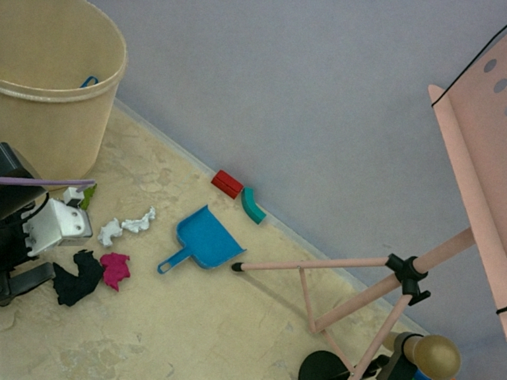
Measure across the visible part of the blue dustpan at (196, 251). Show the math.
Physical span ≈ 10.0 cm
Edges: (178, 223), (208, 269)
Span in the image = sqrt((208 - 178)^2 + (269 - 223)^2) = 55 px
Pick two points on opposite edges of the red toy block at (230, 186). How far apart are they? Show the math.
Physical span ≈ 6.2 cm
Edges: (215, 175), (239, 193)
Span in the image = sqrt((239 - 215)^2 + (193 - 175)^2) = 30 px
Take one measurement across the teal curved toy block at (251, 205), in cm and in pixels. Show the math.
Physical span ≈ 8.2 cm
Edges: (243, 189), (260, 222)
Span in the image = sqrt((260 - 243)^2 + (222 - 189)^2) = 37 px
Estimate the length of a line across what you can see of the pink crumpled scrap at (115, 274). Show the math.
Physical span ≈ 6.1 cm
Edges: (114, 252), (116, 290)
Span in the image = sqrt((116 - 114)^2 + (290 - 252)^2) = 38 px
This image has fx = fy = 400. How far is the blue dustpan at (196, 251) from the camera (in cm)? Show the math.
Depth = focal length * physical span / span in the image = 400 * 10.0 / 55 = 72.7 cm
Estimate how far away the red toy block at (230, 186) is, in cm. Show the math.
Depth = focal length * physical span / span in the image = 400 * 6.2 / 30 = 82.7 cm
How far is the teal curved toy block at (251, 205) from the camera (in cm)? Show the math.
Depth = focal length * physical span / span in the image = 400 * 8.2 / 37 = 88.6 cm
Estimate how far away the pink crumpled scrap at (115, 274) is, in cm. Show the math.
Depth = focal length * physical span / span in the image = 400 * 6.1 / 38 = 64.2 cm
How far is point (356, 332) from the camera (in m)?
0.793
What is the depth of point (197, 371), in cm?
62.3
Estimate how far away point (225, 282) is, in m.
0.733
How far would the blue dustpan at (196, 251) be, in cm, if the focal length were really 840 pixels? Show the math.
Depth = focal length * physical span / span in the image = 840 * 10.0 / 55 = 152.7 cm
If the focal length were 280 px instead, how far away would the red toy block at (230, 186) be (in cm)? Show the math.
Depth = focal length * physical span / span in the image = 280 * 6.2 / 30 = 57.9 cm
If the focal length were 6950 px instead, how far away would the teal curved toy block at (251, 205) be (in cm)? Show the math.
Depth = focal length * physical span / span in the image = 6950 * 8.2 / 37 = 1540.3 cm
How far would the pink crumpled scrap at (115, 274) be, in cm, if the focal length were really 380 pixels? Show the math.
Depth = focal length * physical span / span in the image = 380 * 6.1 / 38 = 61.0 cm
